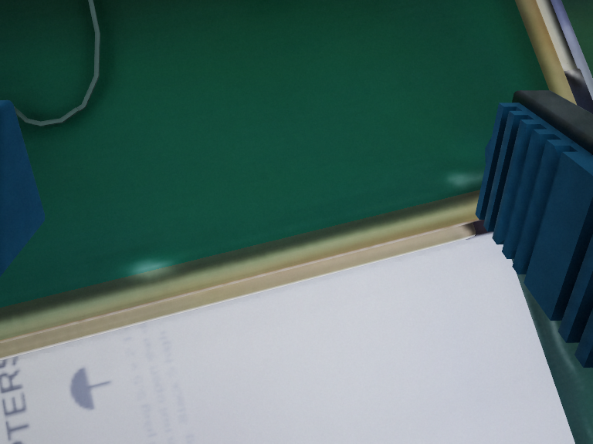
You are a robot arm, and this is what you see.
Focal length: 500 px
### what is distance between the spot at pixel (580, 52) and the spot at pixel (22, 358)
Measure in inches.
15.0 inches

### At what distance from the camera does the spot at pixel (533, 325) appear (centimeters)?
32.3 centimeters

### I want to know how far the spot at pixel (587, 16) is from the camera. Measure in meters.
0.395 meters

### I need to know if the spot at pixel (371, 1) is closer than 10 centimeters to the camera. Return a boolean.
false

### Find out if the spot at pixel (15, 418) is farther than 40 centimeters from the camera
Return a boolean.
false

